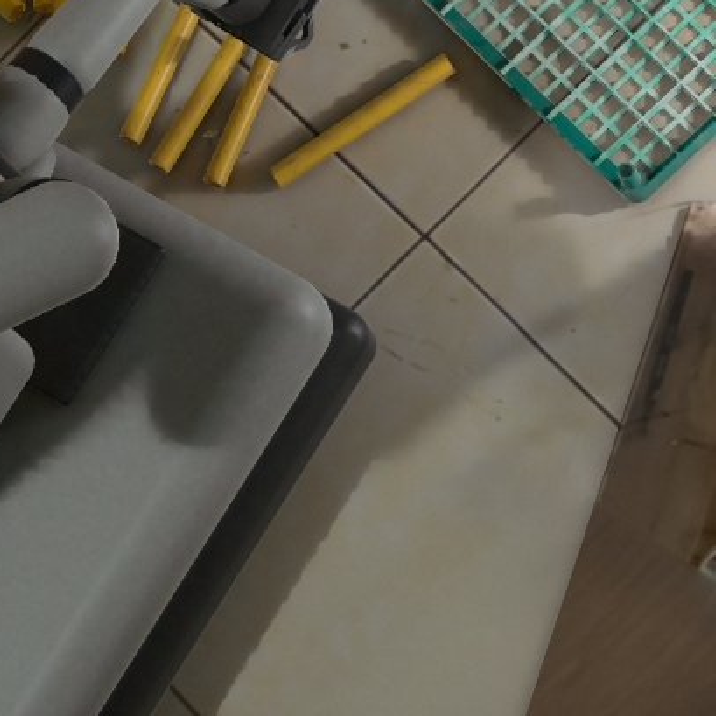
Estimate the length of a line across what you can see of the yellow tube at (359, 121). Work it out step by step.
Physical span ≈ 17.8 cm
Edges: (275, 178), (449, 62)
Span in the image = √((449 − 275)² + (178 − 62)²) = 209 px
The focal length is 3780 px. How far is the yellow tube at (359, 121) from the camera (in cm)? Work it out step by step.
Depth = focal length × physical span / span in the image = 3780 × 17.8 / 209 = 321.9 cm
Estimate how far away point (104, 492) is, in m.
2.969
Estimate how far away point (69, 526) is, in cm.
296.9
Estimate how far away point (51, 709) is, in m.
2.931
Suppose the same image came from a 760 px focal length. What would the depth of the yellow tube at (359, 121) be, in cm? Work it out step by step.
Depth = focal length × physical span / span in the image = 760 × 17.8 / 209 = 64.7 cm
